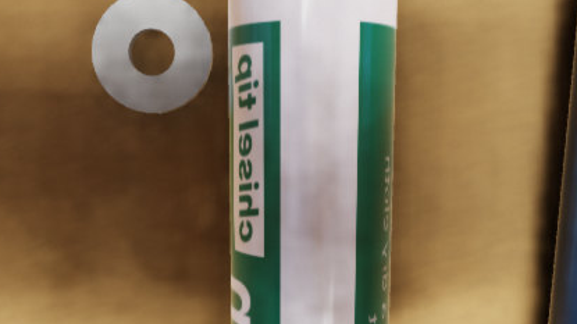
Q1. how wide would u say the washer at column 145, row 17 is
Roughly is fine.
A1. About 2 centimetres

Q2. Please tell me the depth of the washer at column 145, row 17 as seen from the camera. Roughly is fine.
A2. About 10 centimetres

